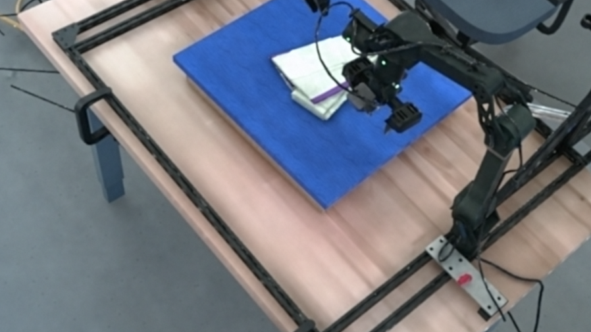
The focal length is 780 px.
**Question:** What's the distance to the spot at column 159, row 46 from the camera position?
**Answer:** 1.83m

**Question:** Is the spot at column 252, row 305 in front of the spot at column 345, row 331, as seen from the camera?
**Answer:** no

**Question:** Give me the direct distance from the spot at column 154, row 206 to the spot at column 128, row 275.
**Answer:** 0.25m

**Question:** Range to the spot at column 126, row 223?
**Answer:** 2.52m

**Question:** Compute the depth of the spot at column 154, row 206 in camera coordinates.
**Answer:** 2.56m

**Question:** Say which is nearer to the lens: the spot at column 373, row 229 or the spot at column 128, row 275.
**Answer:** the spot at column 373, row 229

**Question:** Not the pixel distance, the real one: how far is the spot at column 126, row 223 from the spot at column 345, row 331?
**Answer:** 1.22m

